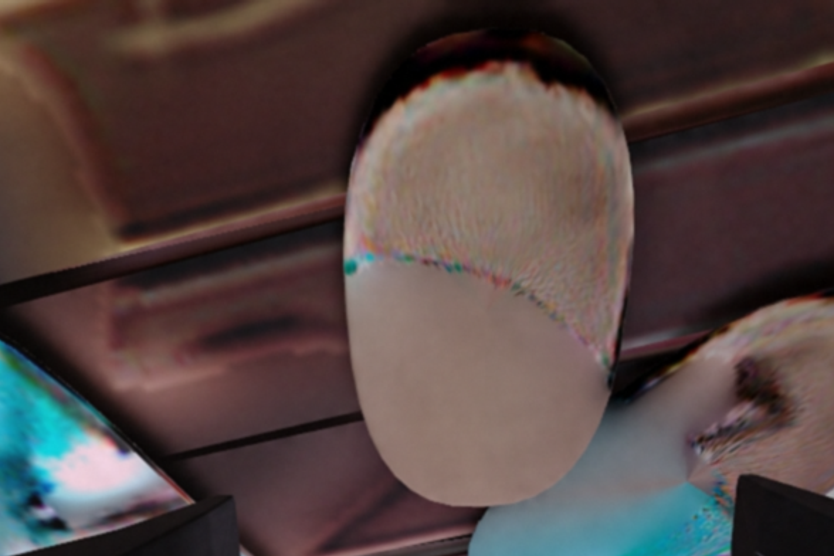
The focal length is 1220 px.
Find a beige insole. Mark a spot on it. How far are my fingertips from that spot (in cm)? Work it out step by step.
Where the fingertips would meet: at (485, 523), depth ≈ 18.6 cm
Beige insole: at (531, 240), depth ≈ 24.2 cm
Forward = object depth - fingertip depth = 24.2 - 18.6 = 5.6 cm
Right of the fingertips ≈ 0.9 cm
Down from the fingertips ≈ -5.1 cm
Distance = sqrt(forward^2 + right^2 + down^2) = sqrt(5.6^2 + 0.9^2 + (-5.1)^2) = 7.6 cm
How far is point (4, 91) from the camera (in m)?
0.23
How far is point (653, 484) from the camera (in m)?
0.29
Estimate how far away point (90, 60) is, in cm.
22.2
